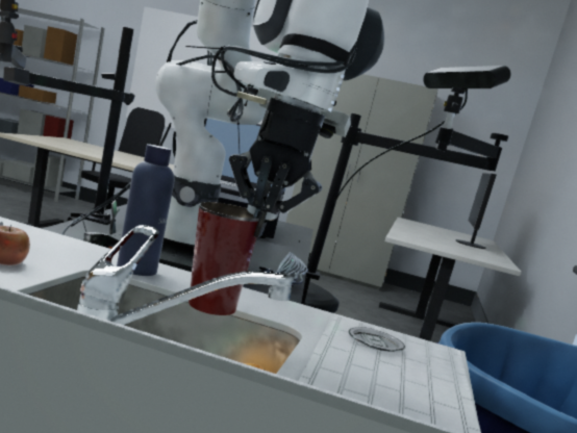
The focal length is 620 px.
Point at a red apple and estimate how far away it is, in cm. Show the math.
Pixel: (8, 246)
Opposite edges: (7, 225), (7, 265)
Apparent size = 265 - 225 = 40 px
Physical size ~ 6.5 cm
Distance from the camera = focal length * physical size / apparent size = 620 * 6.5 / 40 = 100.8 cm
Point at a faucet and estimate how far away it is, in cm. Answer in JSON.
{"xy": [106, 282], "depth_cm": 66.5}
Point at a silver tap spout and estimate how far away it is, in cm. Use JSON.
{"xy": [280, 284], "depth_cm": 61.1}
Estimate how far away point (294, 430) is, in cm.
45.8
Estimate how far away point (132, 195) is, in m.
1.038
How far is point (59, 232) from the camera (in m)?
1.389
